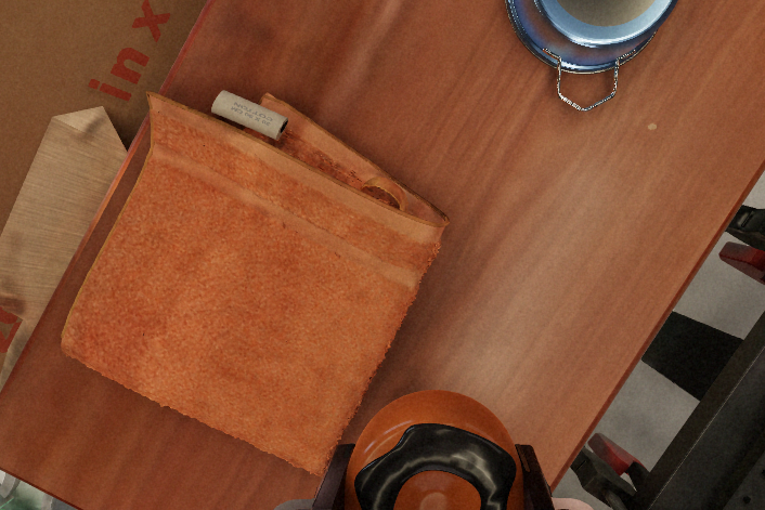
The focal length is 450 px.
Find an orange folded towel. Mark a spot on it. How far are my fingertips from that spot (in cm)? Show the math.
Where the fingertips would meet: pixel (435, 461), depth ≈ 16.7 cm
Orange folded towel: pixel (257, 292), depth ≈ 25.3 cm
Forward = object depth - fingertip depth = 25.3 - 16.7 = 8.6 cm
Right of the fingertips ≈ -10.1 cm
Down from the fingertips ≈ -5.2 cm
Total distance = √(forward² + right² + down²) = √(8.6² + (-10.1)² + (-5.2)²) = 14.2 cm
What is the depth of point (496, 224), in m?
0.284
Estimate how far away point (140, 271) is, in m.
0.257
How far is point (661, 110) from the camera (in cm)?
27.8
